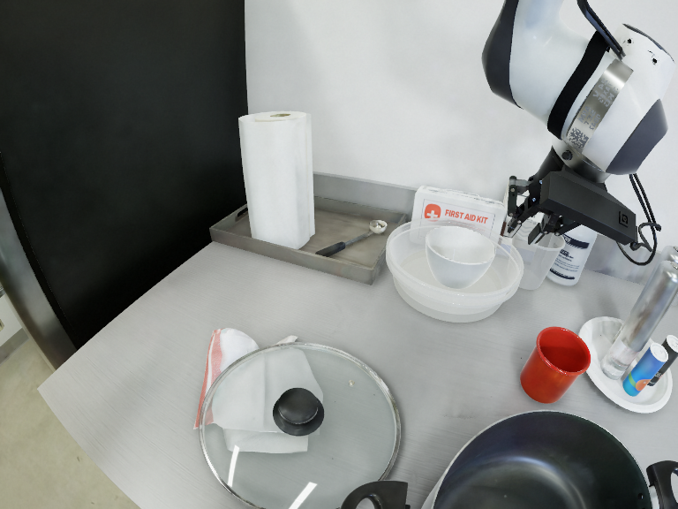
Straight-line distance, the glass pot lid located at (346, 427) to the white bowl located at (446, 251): 0.402 m.
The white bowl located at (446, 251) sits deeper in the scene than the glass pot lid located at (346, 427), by 0.281 m.
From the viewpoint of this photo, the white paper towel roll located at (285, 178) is 0.613 m away.
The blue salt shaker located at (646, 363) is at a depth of 0.320 m.
